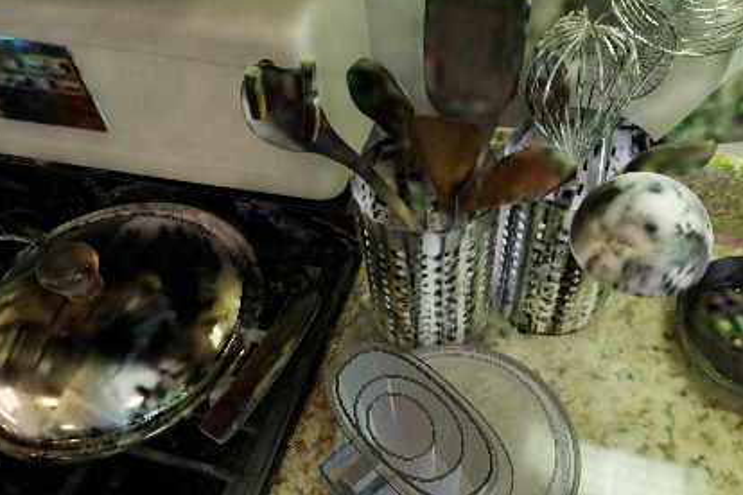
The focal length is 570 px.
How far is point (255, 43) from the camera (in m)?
0.418
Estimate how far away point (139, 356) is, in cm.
44.7
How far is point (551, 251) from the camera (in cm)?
46.2
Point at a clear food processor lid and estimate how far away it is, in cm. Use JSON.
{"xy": [460, 492], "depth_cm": 34.0}
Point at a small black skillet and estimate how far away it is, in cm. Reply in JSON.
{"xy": [727, 323], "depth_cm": 55.1}
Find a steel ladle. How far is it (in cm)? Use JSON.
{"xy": [627, 225], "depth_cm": 32.9}
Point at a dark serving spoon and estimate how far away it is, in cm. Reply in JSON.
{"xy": [381, 94], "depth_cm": 41.8}
